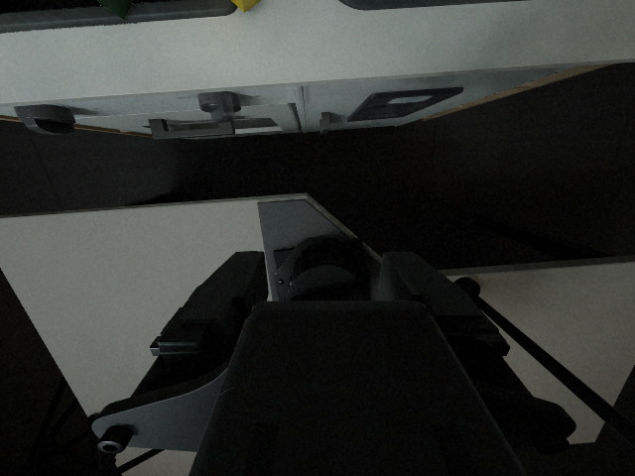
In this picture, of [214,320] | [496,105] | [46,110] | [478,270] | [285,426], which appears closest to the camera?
[285,426]

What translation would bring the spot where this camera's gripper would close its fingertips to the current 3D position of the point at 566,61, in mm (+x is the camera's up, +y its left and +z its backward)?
(153, -192, -75)

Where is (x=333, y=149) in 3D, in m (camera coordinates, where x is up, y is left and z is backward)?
(0.275, -0.051, -0.718)

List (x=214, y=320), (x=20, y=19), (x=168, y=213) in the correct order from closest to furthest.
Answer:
(x=214, y=320)
(x=20, y=19)
(x=168, y=213)

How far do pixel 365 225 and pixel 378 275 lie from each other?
0.45 metres

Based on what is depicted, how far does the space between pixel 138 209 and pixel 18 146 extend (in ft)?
2.48

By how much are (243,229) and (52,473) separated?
1.66m

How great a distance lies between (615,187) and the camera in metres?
0.79

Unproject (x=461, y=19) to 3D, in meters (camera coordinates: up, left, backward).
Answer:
(0.161, -0.106, -0.171)

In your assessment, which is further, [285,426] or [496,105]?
[496,105]

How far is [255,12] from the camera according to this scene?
166 millimetres

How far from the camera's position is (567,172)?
76.6cm

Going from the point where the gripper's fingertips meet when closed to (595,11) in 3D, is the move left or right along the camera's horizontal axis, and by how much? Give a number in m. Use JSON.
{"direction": "right", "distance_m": 0.204}

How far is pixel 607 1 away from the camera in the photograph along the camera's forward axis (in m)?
0.17

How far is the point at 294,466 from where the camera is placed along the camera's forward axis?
0.73 inches

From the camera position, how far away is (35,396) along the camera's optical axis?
1.01 meters

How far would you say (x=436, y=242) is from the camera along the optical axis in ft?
2.74

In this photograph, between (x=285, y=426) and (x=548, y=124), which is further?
(x=548, y=124)

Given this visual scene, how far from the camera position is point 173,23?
166mm

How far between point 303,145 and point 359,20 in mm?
562

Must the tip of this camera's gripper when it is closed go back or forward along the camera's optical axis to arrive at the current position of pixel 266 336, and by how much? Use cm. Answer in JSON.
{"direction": "back", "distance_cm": 7.7}

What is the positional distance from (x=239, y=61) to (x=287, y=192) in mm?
584

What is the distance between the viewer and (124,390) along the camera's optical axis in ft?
1.47

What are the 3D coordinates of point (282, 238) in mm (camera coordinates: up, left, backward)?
(-1, 53, -350)

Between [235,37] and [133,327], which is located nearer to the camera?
[235,37]

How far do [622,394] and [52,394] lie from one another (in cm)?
266.0

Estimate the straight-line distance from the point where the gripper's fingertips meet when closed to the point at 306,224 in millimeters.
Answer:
240
